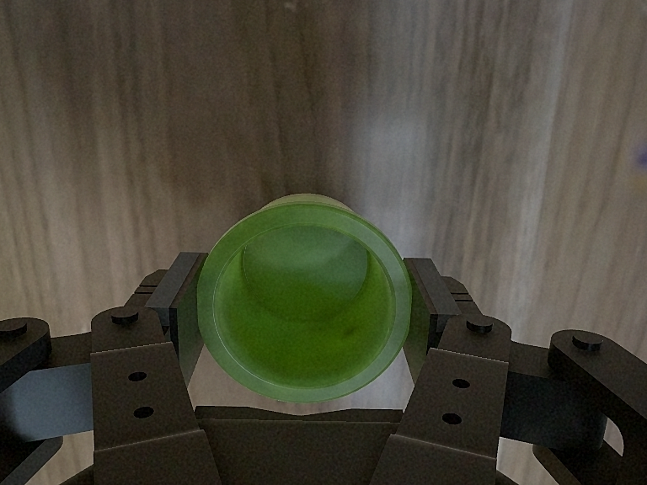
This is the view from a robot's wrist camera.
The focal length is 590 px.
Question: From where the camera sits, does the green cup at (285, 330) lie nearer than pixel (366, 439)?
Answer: No.

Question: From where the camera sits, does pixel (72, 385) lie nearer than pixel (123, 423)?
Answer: No.

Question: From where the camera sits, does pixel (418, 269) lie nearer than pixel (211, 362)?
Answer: Yes.

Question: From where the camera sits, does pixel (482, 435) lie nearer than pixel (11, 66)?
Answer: Yes.

